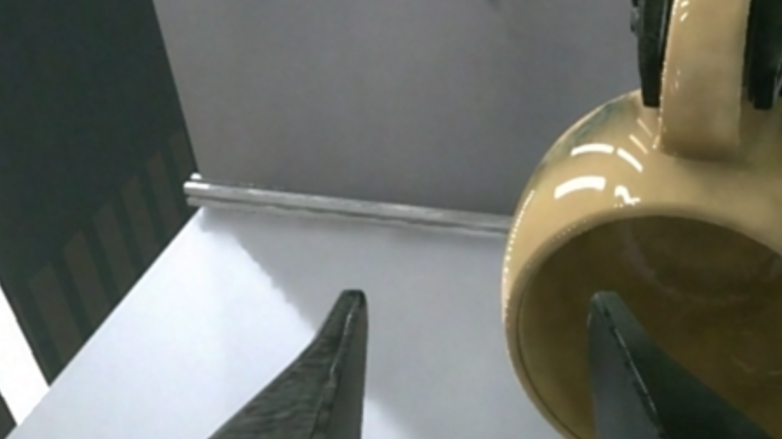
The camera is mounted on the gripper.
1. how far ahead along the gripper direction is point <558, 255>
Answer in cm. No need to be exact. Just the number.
8
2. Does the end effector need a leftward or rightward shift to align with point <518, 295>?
right
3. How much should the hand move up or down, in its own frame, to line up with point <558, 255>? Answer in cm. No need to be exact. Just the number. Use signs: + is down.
1
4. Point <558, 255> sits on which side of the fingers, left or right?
right
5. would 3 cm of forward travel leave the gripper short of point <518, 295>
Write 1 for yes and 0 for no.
0
